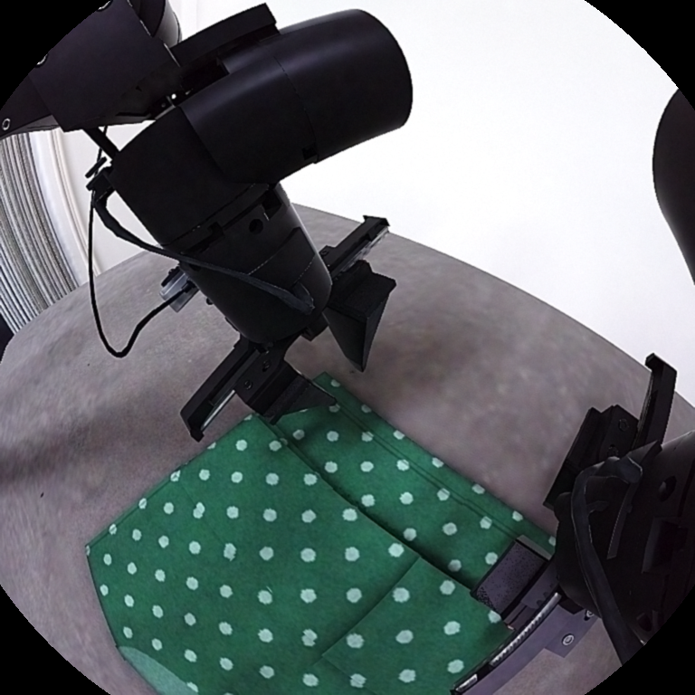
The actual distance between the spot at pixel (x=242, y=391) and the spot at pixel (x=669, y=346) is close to 481 millimetres.
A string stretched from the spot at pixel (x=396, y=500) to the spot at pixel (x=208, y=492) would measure 126 millimetres.
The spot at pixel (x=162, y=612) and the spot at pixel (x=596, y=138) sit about 577 millimetres from each other.
